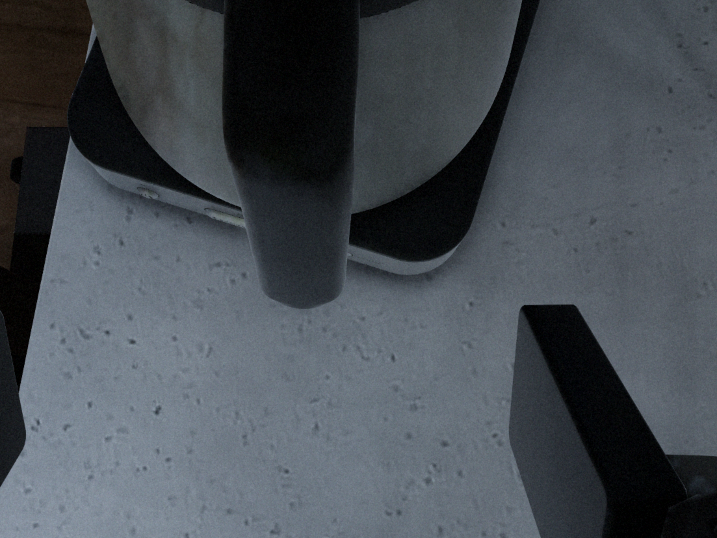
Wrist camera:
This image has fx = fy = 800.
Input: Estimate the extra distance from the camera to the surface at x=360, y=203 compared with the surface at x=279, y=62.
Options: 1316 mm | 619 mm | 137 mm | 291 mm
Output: 137 mm
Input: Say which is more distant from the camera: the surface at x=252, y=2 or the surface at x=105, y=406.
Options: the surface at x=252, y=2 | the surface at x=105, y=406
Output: the surface at x=105, y=406
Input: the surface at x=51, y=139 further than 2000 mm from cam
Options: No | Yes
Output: No
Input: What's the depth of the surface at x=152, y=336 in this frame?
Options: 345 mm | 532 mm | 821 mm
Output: 345 mm
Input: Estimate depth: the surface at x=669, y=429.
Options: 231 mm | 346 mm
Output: 346 mm
